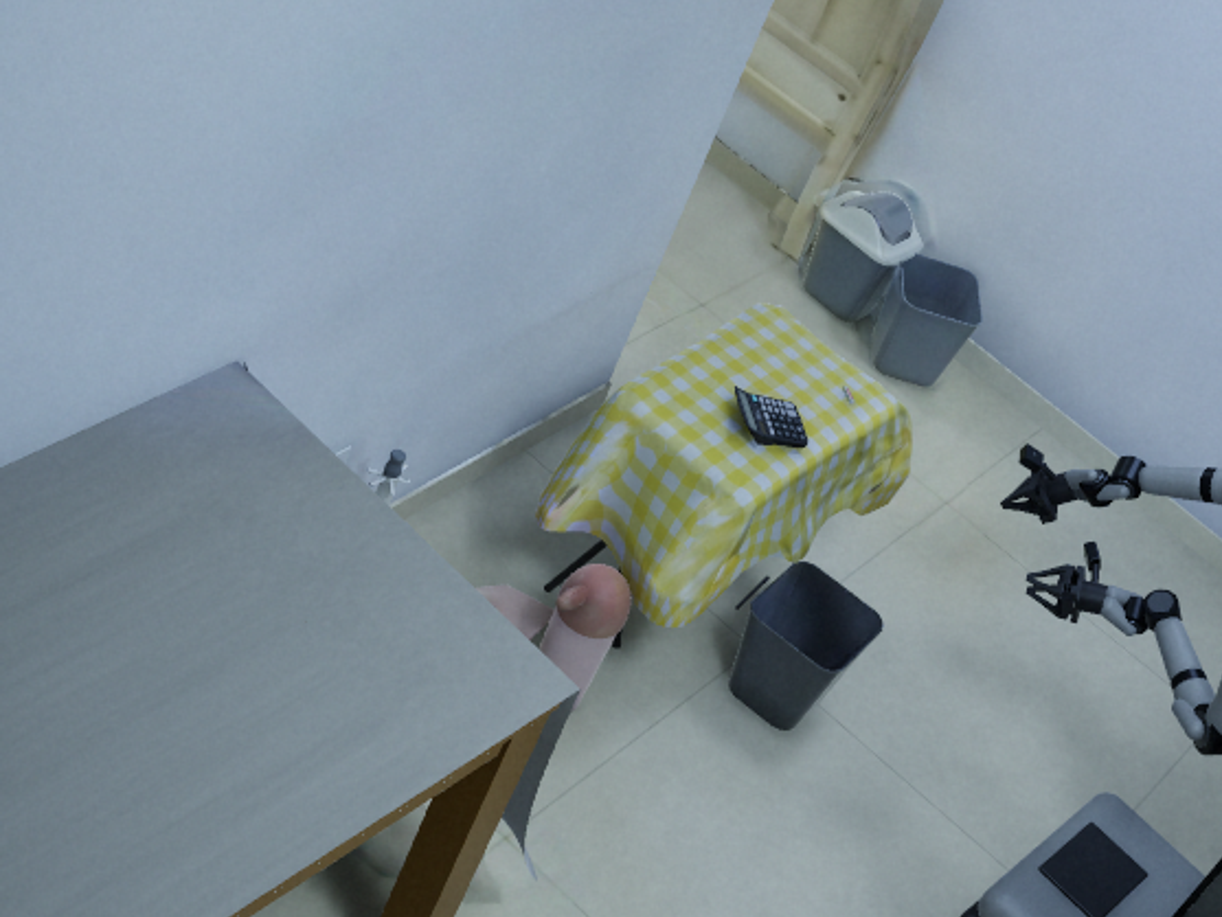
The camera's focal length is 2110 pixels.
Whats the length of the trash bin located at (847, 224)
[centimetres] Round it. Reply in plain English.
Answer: The estimate for the length of the trash bin located at (847, 224) is 26 centimeters.
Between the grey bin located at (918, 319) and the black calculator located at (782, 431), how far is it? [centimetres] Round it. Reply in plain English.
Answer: The real-world distance between the black calculator located at (782, 431) and the grey bin located at (918, 319) is approximately 126 centimeters.
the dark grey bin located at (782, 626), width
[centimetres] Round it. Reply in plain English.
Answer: In reality, the dark grey bin located at (782, 626) is 31 centimeters wide.
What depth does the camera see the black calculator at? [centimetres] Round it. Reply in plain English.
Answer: The black calculator appears at a camera distance of 403 centimeters.
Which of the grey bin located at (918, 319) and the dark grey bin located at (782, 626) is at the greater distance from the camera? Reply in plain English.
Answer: As for the grey bin located at (918, 319) and the dark grey bin located at (782, 626), the farther away is the grey bin.
